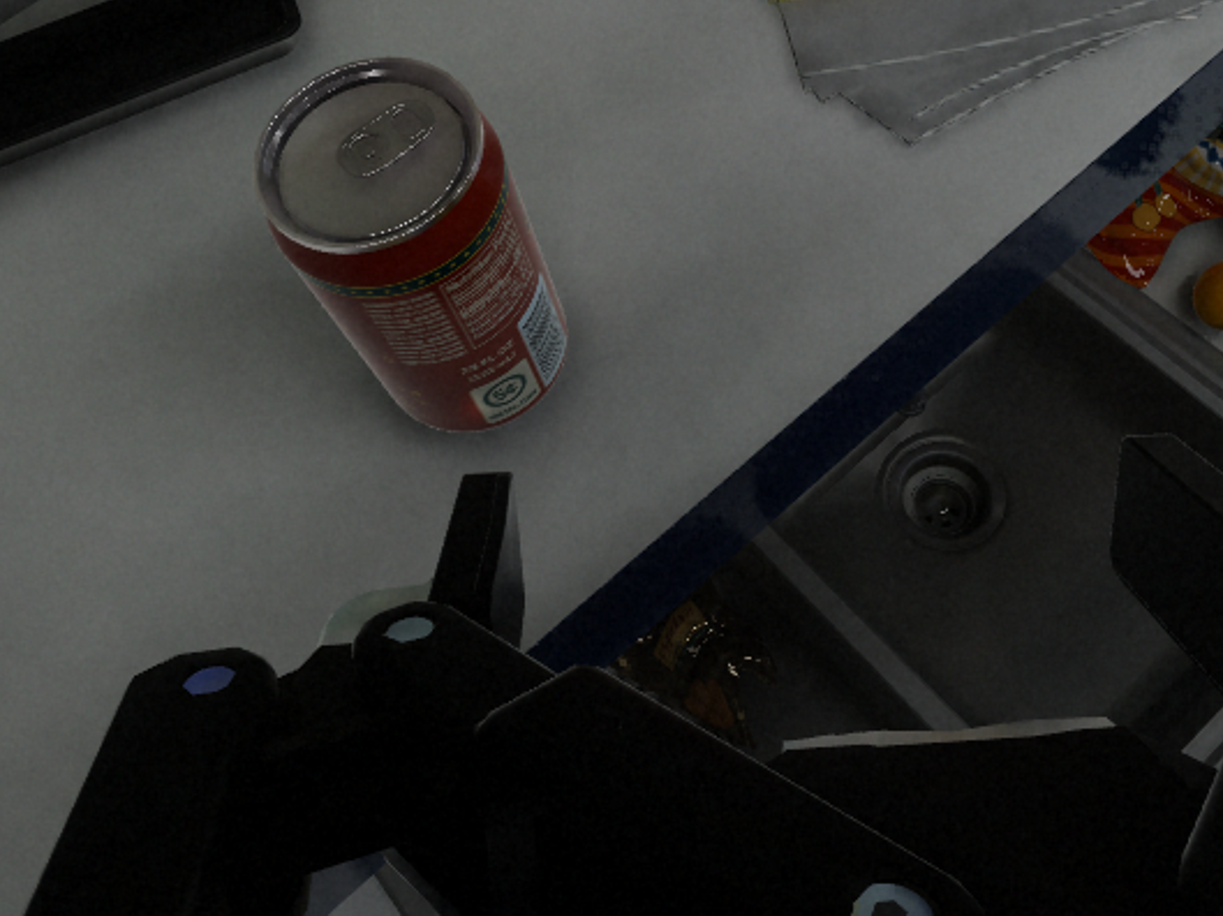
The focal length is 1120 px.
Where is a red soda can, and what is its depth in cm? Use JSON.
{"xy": [442, 283], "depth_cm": 25.7}
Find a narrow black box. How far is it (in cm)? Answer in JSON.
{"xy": [239, 5], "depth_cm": 42.3}
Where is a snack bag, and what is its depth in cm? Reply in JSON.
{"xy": [1198, 167], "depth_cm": 102.4}
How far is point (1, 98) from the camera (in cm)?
41.6
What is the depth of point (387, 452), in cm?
33.6
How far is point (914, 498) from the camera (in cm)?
114.4
